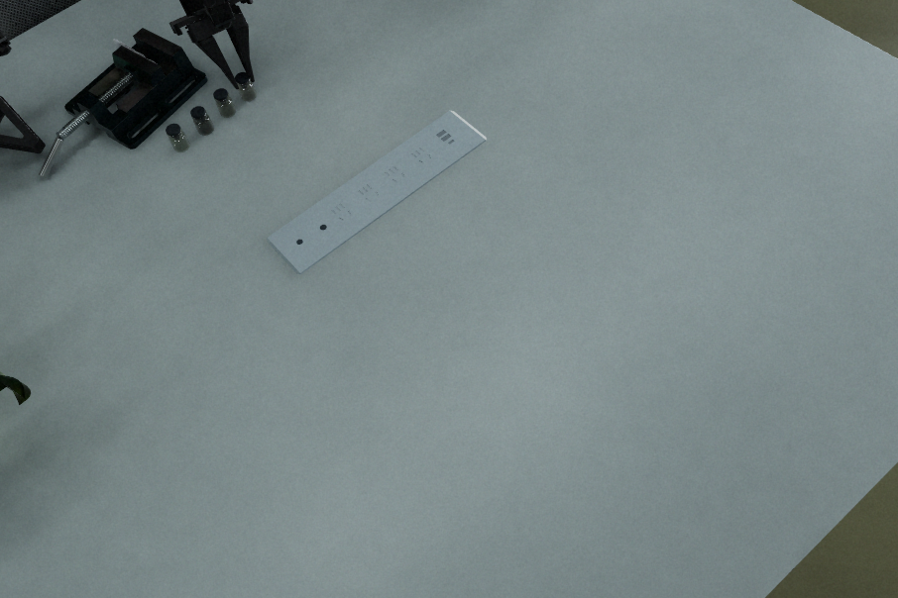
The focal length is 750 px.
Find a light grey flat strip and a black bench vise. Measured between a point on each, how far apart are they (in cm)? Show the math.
Light grey flat strip: pixel (380, 187), depth: about 91.8 cm
Black bench vise: pixel (121, 78), depth: about 99.1 cm
Gap across the image: about 38.3 cm
Depth gap = 99.1 - 91.8 = 7.3 cm
Total distance = sqrt(gap across the image^2 + depth gap^2) = sqrt(38.3^2 + 7.3^2) = 39.0 cm
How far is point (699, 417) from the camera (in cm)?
75.4
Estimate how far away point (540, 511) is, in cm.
72.2
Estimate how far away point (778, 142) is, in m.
0.906
